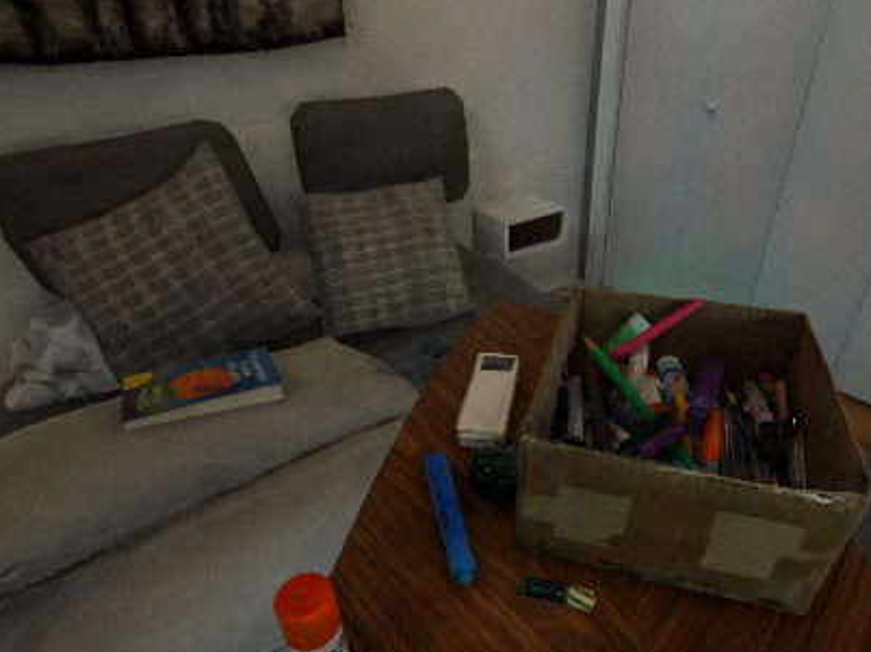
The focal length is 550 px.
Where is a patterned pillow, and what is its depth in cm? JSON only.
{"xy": [191, 261], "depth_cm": 137.8}
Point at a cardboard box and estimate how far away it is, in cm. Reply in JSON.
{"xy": [720, 551], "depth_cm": 34.6}
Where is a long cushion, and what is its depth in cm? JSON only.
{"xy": [63, 525], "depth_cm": 71.8}
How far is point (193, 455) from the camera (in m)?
0.83
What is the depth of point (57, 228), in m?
1.51
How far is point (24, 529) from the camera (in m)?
0.70
